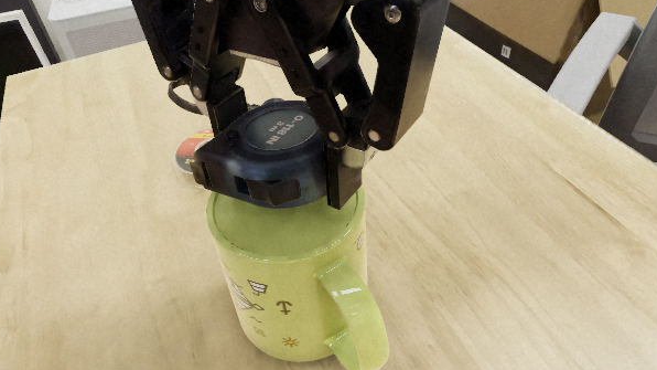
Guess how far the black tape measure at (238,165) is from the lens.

around 21.4 cm

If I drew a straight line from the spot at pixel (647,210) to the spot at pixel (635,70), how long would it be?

around 31.0 cm

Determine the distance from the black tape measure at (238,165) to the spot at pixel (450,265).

around 18.3 cm

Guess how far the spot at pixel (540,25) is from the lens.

around 125.3 cm

